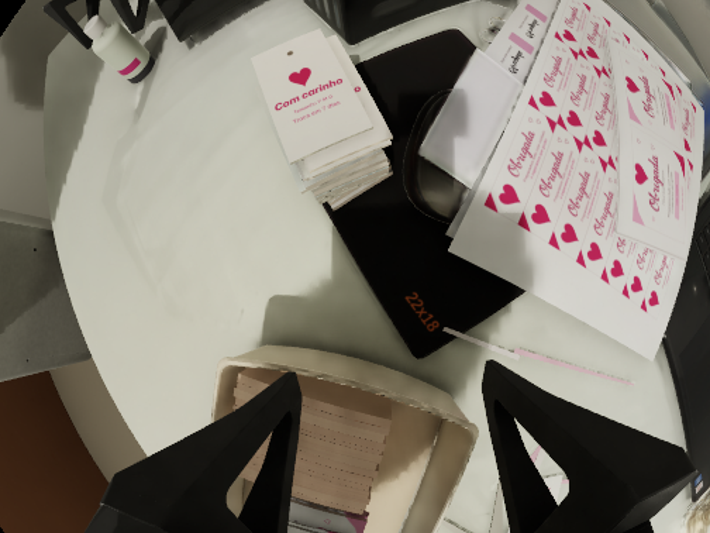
Please tell me the depth of the pink printed sheets at pixel (643, 151) as seen from the camera. I need it in cm. Roughly is fine. Reply in plain English. -> 17 centimeters.
How far does the surface at (437, 257) sit from the pink printed sheets at pixel (643, 151)? I need it in cm. Roughly is fine. Reply in plain English. -> They're about 20 centimeters apart.
Compute the depth of the surface at (485, 119) in camera coordinates. I need it in cm. Roughly is fine. Reply in plain English. -> 18 centimeters.
What's the depth of the surface at (420, 506) in this frame? I need it in cm. Roughly is fine. Reply in plain English. -> Roughly 17 centimeters from the viewpoint.
How far is the surface at (175, 182) from me, looking through this camera? I need it in cm. Roughly is fine. Reply in plain English. -> It's about 24 centimeters away.
The surface at (154, 494) and the surface at (357, 150): distance? I need it in cm. Roughly is fine. Reply in plain English. -> About 16 centimeters, straight-line.
need distance the surface at (485, 119) to the surface at (175, 182)
I need it in cm. Roughly is fine. Reply in plain English. -> The distance is about 24 centimeters.
The surface at (154, 494) and the surface at (379, 241): which of them is farther from the lens? Reply in plain English. -> Farther: the surface at (379, 241)
